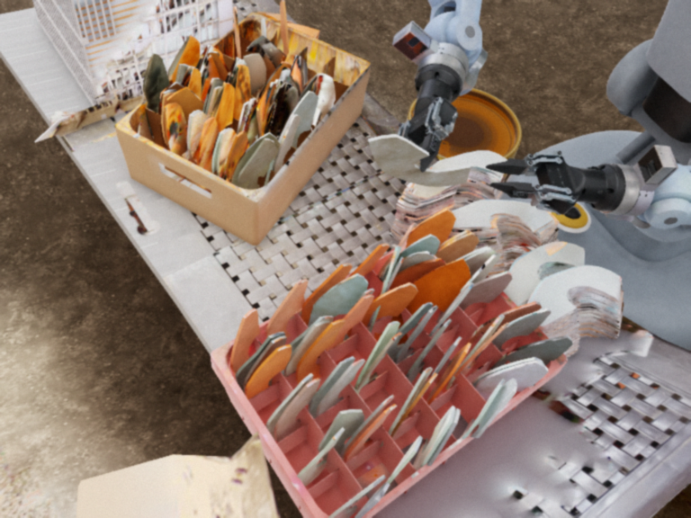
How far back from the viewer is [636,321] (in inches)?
53.69

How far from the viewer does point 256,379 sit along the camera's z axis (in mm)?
929

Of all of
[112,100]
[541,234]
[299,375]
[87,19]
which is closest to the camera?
[299,375]

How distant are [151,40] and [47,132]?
0.27m

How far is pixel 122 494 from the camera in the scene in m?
0.73

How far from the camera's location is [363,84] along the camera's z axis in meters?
1.39

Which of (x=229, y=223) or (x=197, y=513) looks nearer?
(x=197, y=513)

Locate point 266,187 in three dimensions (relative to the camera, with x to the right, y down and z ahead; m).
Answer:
(-0.132, -0.120, 1.155)

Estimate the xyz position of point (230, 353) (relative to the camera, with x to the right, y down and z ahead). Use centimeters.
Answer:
(-16.2, 13.4, 97.4)

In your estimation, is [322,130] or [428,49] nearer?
[428,49]

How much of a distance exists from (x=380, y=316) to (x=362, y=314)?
1.94 inches

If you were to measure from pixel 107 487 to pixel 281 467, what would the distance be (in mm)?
220

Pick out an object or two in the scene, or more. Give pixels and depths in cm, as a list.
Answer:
- red divided crate [318,357]: 101.8 cm
- yellow divided crate [272,115]: 122.3 cm
- white slatted basket [57,17]: 135.1 cm

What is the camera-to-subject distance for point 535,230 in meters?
1.14

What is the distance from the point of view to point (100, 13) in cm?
123.4

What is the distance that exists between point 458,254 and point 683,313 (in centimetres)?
58.8

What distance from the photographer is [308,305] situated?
1.02 m

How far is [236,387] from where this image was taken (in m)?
0.93
